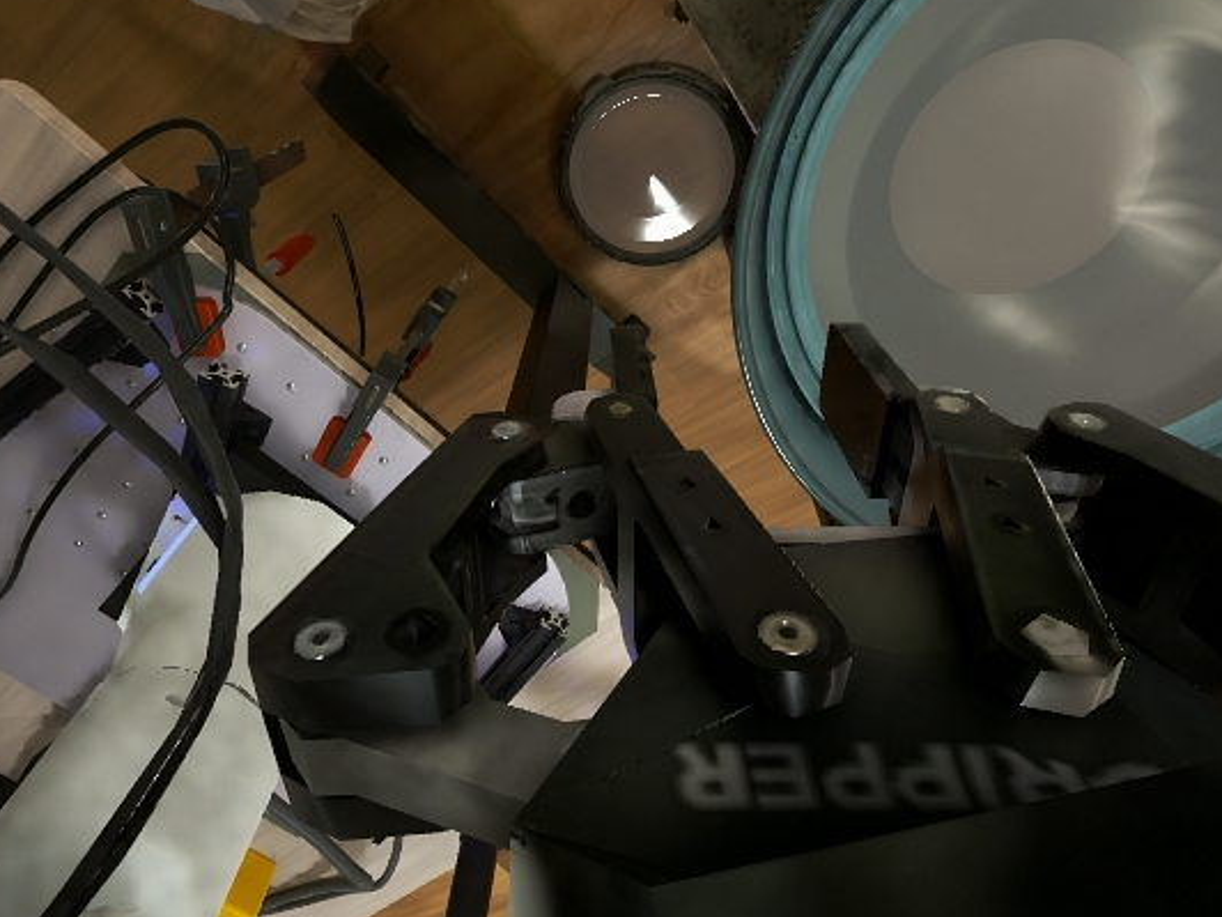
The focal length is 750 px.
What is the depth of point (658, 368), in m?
1.363
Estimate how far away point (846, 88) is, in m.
0.275
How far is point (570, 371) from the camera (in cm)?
97.3
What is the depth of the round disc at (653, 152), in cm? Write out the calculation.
True size ≈ 30.0 cm
Edge pixels: (629, 264), (672, 71)
Size in the image = √((672 - 629)² + (264 - 71)²) = 198 px
Distance from the camera = focal length · true size / size in the image = 750 · 30.0 / 198 = 113.6 cm
